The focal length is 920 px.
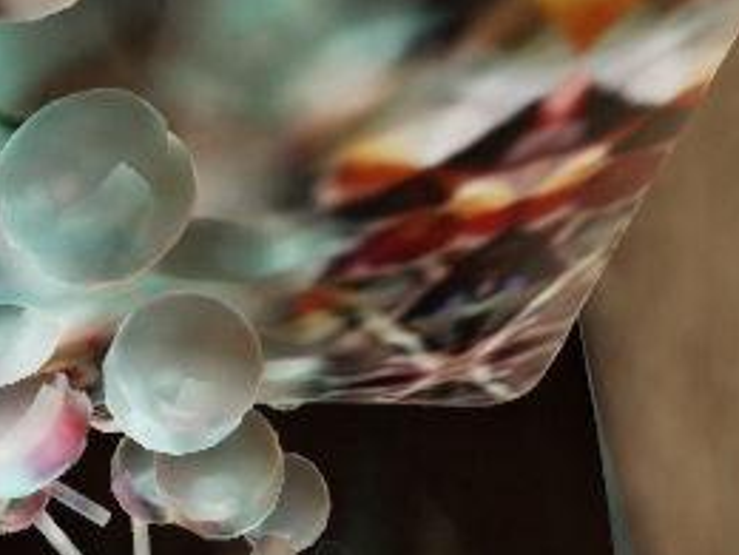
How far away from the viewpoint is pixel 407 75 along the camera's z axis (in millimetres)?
144

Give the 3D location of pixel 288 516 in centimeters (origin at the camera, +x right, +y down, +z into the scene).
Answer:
(-2.2, 6.3, 25.4)

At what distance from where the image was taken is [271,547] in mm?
73

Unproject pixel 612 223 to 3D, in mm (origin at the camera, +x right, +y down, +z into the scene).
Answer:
(57, -13, 217)

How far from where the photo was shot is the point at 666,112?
18.0 centimetres

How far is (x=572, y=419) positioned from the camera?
362 mm

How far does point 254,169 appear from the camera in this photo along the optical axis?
155mm

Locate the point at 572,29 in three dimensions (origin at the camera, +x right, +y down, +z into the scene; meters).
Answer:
(0.033, -0.040, 0.145)

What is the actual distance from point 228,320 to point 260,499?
0.051 m

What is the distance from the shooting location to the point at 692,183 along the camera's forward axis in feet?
0.918

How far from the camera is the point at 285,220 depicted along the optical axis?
0.558 ft

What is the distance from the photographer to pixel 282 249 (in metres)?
0.179

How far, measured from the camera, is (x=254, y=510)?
193 millimetres
